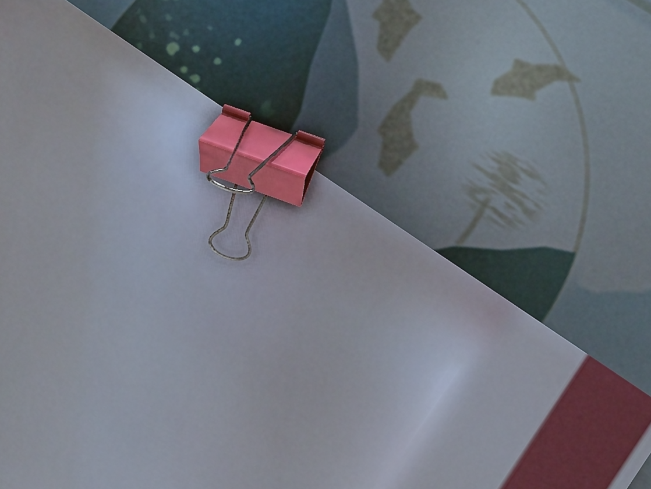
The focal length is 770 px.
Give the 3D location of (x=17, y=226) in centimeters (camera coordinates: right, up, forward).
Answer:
(-14.2, 0.8, 35.3)

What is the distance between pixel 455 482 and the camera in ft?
1.067

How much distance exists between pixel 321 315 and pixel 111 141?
0.126 m

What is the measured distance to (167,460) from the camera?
33.5cm

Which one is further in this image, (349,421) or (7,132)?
(7,132)

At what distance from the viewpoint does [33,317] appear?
1.140 ft

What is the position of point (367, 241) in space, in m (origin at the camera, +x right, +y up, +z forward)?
(0.018, 0.001, 0.341)

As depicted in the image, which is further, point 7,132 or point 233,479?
point 7,132

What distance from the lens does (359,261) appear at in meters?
0.340

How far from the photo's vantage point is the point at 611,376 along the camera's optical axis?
0.326 meters

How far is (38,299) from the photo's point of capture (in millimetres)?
348

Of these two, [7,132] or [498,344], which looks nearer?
[498,344]

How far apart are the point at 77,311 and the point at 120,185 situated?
0.199 ft

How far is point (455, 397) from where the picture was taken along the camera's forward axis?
1.082 feet

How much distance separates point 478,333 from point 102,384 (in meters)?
0.168

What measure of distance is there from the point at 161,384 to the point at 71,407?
0.042 m

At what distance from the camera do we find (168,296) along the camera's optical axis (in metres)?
0.344
